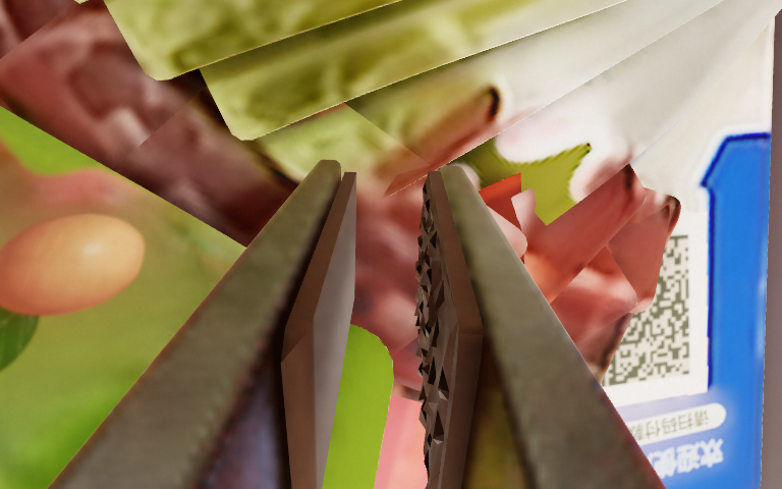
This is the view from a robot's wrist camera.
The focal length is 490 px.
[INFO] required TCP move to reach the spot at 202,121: 3.7 cm to the left, then 1.7 cm up, then 1.8 cm forward
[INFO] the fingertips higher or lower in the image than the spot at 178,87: lower
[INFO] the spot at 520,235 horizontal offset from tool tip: 3.0 cm to the right
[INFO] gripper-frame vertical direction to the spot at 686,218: down
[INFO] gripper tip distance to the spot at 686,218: 13.8 cm
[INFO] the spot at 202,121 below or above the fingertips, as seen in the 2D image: above
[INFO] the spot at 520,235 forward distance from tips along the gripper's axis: 2.2 cm
